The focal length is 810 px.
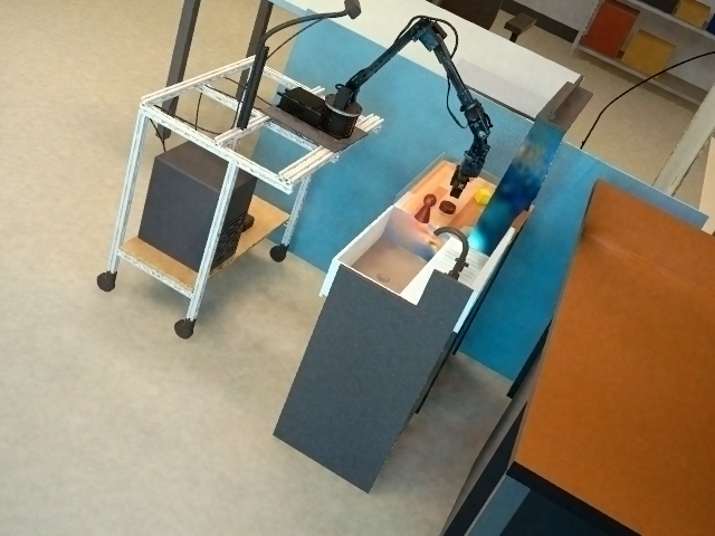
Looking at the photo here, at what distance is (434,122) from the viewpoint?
2401 mm

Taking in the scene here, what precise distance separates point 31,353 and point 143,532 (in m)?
0.563

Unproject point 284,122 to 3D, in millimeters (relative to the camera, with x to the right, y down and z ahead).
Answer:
(-182, -364, 2032)

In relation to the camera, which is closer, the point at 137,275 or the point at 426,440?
the point at 426,440

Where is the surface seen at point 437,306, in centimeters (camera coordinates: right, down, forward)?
(16.4, 7.9, 166.9)

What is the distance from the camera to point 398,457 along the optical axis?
209.7cm

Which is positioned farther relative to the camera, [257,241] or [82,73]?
[82,73]

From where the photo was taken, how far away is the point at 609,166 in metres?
2.254

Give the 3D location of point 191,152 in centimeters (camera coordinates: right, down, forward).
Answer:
(-43.1, -30.0, 211.6)

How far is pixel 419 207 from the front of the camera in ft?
6.741

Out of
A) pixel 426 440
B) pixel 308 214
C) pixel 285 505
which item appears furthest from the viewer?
pixel 308 214

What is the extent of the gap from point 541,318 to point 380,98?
2.674 ft

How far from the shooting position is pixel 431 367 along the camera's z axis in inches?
68.38

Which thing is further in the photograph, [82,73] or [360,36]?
[82,73]

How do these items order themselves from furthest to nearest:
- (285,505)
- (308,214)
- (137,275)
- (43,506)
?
(308,214), (137,275), (285,505), (43,506)

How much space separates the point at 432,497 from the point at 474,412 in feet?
1.245

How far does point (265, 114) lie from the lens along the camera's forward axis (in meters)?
2.045

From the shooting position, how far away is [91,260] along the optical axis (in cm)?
232.0

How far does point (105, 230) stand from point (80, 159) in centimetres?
40.1

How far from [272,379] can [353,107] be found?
744 millimetres

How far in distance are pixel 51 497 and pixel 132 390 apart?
360 mm

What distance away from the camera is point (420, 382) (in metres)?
1.764

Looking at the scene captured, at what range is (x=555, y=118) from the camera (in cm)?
179.8
